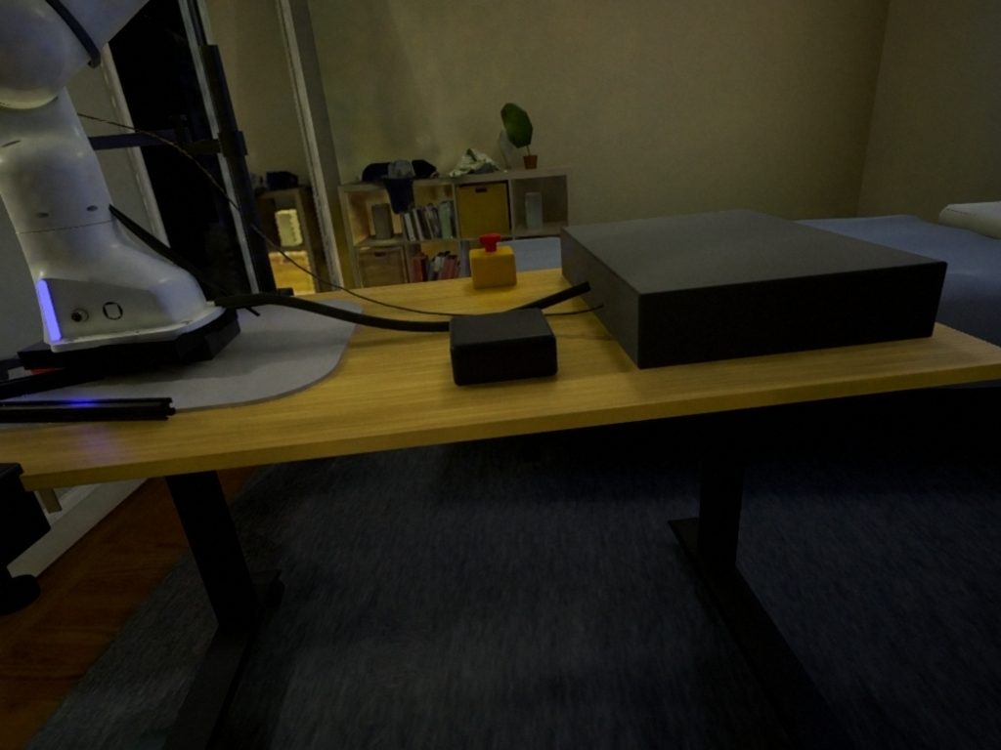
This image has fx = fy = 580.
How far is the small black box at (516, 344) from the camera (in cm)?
63.4
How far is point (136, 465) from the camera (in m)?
0.560
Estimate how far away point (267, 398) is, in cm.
66.5
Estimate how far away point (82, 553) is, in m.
1.652
